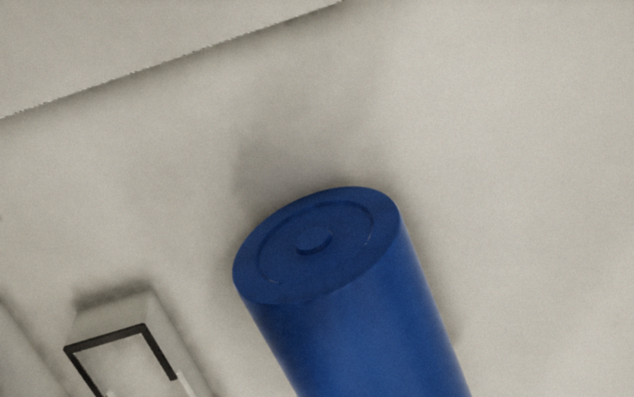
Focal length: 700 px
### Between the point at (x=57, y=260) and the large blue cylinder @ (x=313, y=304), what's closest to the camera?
the large blue cylinder @ (x=313, y=304)

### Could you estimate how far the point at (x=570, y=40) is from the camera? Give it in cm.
roughly 13.1 centimeters

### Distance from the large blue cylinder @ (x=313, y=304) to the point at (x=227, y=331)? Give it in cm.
roughly 5.2 centimeters

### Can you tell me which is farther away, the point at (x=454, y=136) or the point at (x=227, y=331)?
the point at (x=227, y=331)

